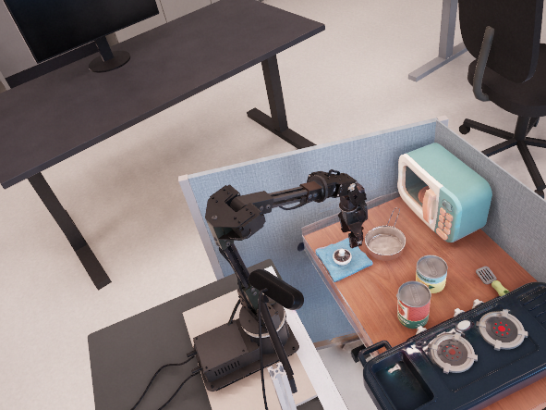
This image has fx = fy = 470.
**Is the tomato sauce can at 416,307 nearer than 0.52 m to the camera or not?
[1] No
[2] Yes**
1

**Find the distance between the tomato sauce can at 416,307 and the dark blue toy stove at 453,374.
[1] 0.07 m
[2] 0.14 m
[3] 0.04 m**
2

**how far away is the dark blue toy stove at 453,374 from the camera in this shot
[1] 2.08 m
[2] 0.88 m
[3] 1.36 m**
2

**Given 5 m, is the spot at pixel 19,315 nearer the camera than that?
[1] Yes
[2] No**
1

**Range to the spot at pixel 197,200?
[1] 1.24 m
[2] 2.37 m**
1

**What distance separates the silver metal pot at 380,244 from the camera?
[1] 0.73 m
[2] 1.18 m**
2

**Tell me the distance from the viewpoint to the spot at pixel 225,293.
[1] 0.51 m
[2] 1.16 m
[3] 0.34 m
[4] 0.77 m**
2

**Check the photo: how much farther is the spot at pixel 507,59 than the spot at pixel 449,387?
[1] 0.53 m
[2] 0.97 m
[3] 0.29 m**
2

